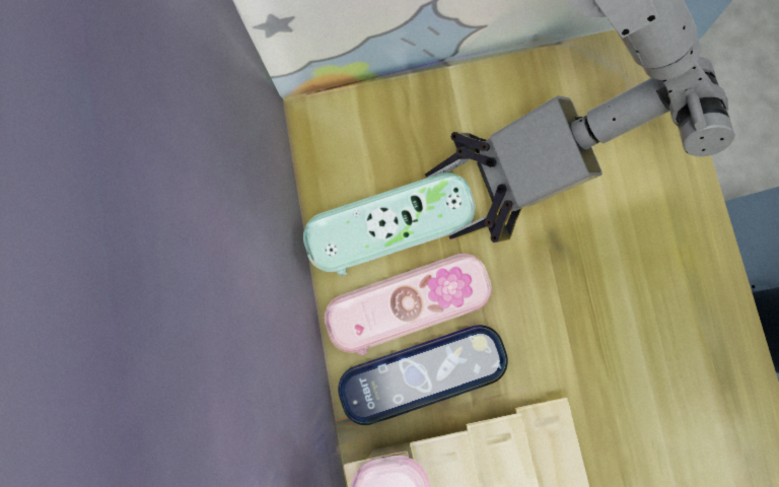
Actual length of the dark blue pencil case at (405,369), please. Answer in cm. Answer: Around 22.0 cm, longest side.
What would a ruler say the mint green pencil case at (376,224) is, lengthwise, in cm? Answer: Roughly 21.7 cm.
depth from camera for the mint green pencil case at (376,224)
Answer in cm. Answer: Depth: 88.6 cm.
In the real world, how wide is the dark blue pencil case at (405,369), in cm? Answer: The dark blue pencil case at (405,369): about 7.7 cm.
is the mint green pencil case at (376,224) thinner than 6 cm across
Yes or no? Answer: no
Could you tell me how long the pink pencil case at (425,308) is in the real world, in cm? Answer: 21.9 cm, roughly.
How wide is the pink pencil case at (425,308), so I know how far to open the claw, in cm? Answer: Around 7.6 cm across.
